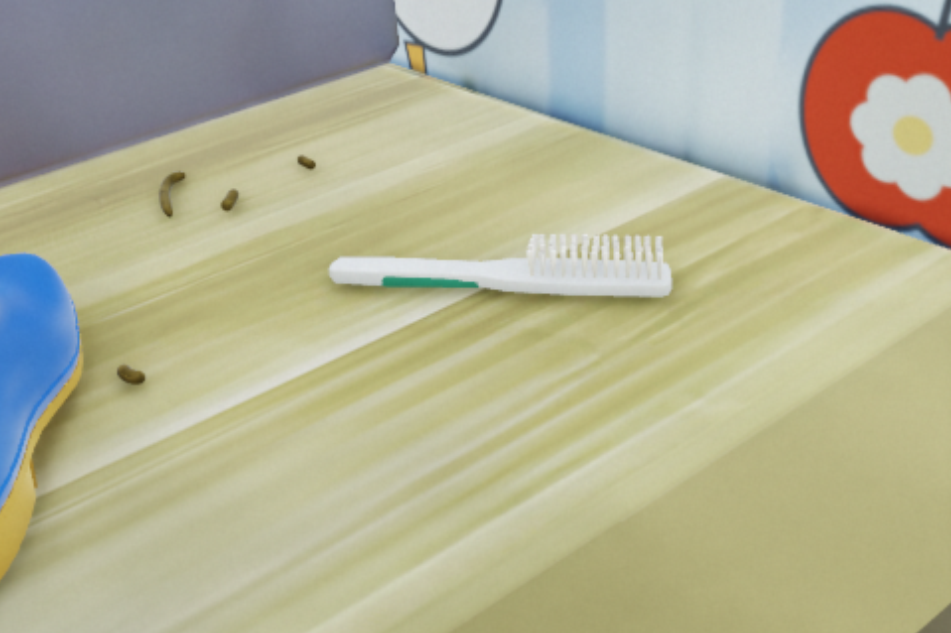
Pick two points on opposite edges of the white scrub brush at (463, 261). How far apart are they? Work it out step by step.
Actual size: about 17.9 cm
Opposite edges: (337, 259), (668, 266)
Size in pixels = sqrt((668 - 337)^2 + (266 - 259)^2) = 331 px
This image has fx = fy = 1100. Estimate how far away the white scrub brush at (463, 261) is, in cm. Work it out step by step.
Distance = focal length * actual size / size in pixels = 1100 * 17.9 / 331 = 59.5 cm
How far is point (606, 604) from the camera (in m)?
0.387
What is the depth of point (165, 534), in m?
0.446
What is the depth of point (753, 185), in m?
0.677
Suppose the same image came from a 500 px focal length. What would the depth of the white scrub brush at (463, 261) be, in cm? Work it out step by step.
Distance = focal length * actual size / size in pixels = 500 * 17.9 / 331 = 27.0 cm
